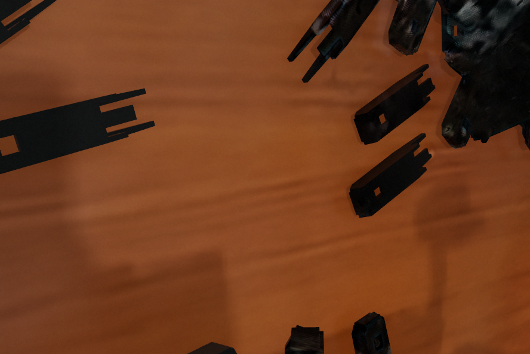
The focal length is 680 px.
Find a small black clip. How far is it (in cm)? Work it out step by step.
Pixel: (33, 130)
Endpoints: (65, 105), (78, 151)
Size in the image = sqrt((78 - 65)^2 + (151 - 105)^2) = 48 px
Actual size ≈ 1.3 cm
Distance from the camera = focal length * actual size / size in the image = 680 * 1.3 / 48 = 18.4 cm
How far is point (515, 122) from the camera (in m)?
0.334
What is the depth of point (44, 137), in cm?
18.2
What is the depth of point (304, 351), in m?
0.127
